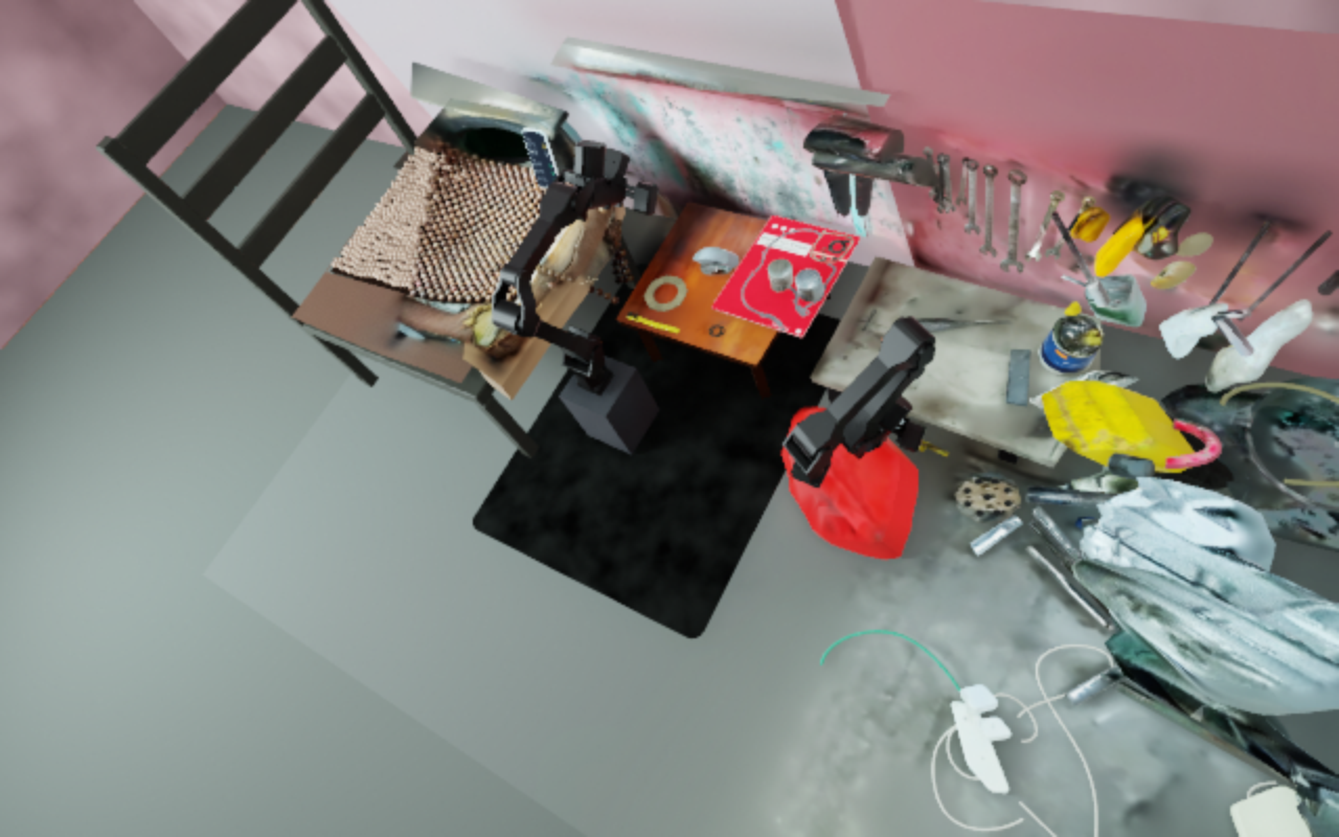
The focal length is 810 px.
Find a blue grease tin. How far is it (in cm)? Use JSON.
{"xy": [1057, 354], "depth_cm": 165.0}
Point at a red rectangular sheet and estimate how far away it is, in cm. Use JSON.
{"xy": [752, 291], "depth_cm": 190.3}
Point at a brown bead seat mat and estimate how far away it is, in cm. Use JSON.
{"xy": [367, 235], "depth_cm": 207.1}
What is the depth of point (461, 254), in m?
2.008
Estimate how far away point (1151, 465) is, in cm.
148.7
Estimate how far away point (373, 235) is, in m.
2.064
